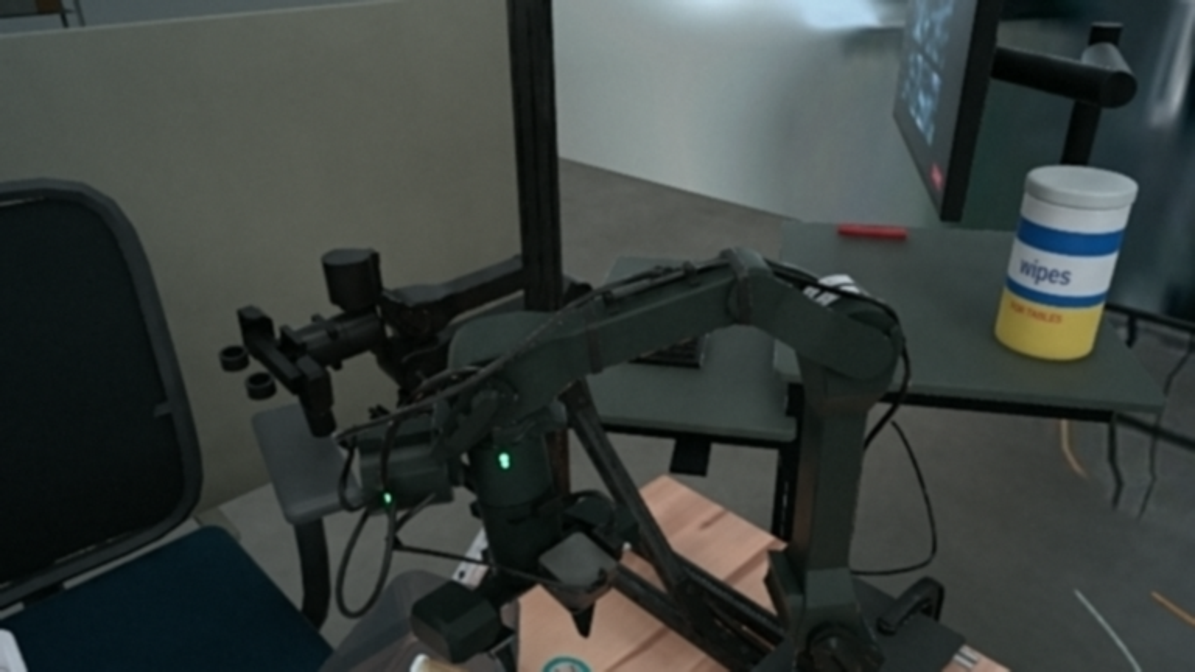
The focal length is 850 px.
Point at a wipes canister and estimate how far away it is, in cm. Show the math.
Location: (1075, 209)
Edges: (1045, 359), (1084, 168)
Apparent size = √((1084 - 1045)² + (359 - 168)²) = 195 px
Real size ≈ 24.1 cm
Depth = focal length · real size / apparent size = 850 · 24.1 / 195 = 105.1 cm
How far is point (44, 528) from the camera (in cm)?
116.6
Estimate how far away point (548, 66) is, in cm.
74.4
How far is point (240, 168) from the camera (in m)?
2.151
